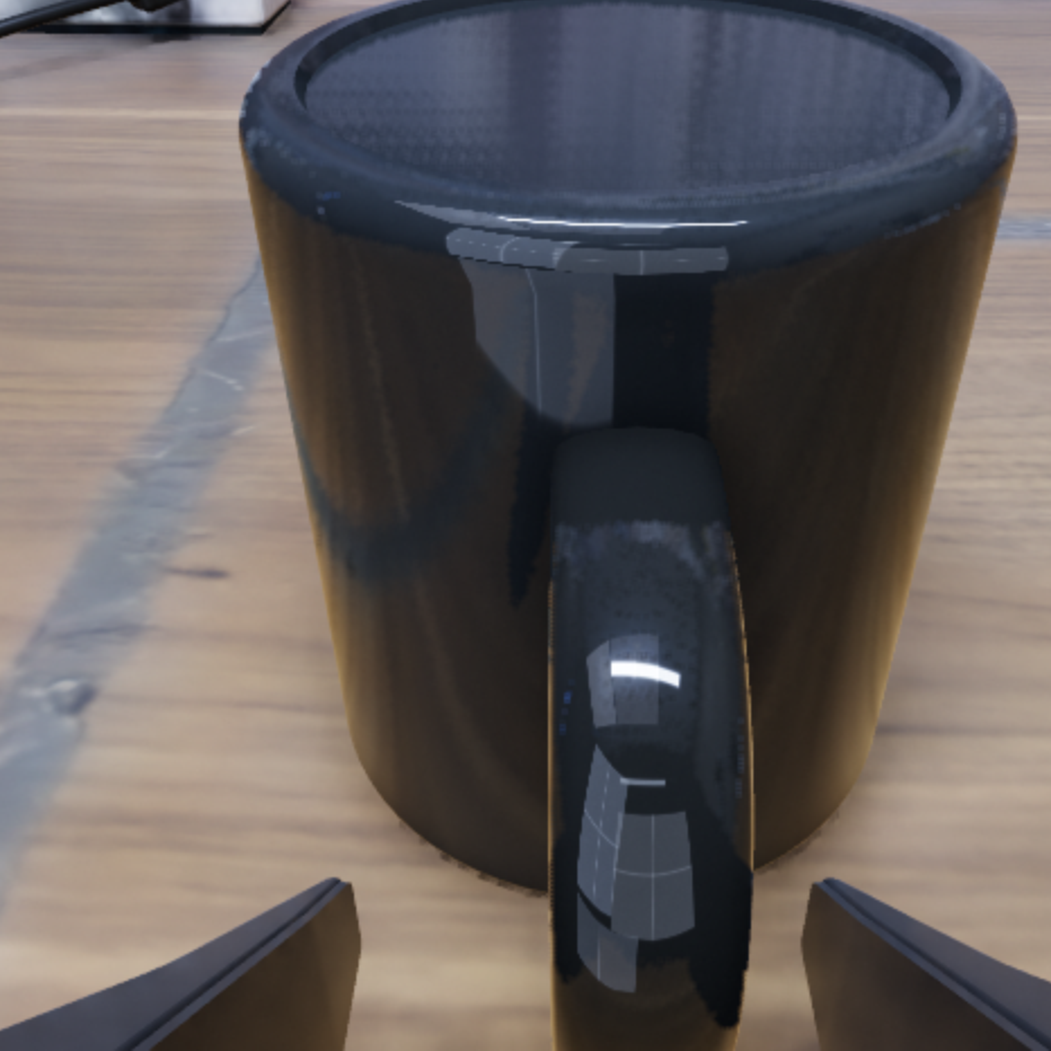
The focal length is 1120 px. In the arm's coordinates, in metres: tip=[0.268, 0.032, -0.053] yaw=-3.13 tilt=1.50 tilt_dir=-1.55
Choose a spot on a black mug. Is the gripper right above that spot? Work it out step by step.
Black mug: at (693, 454)
Spot straight below the gripper: (581, 973)
Offset right in the picture ≈ 0.010 m
Offset up in the picture ≈ 0.019 m
Picture right, in the arm's axes = (cos(yaw), sin(yaw)) = (cos(-3.13), sin(-3.13)) = (-1.000, -0.012)
Picture up, in the arm's axes = (-sin(yaw), cos(yaw)) = (0.012, -1.000)
Move = offset right · picture right + offset up · picture up = 0.010 · (-1.000, -0.012) + 0.019 · (0.012, -1.000) = (-0.010, -0.019) m
New position = tip + move = (0.268, 0.032) + (-0.010, -0.019) = (0.258, 0.013) m
Distance to move = √((-0.010)² + (-0.019)²) = 0.021 m
Lined up (within 0.02 m)? 0.021 ≥ 0.02, so no
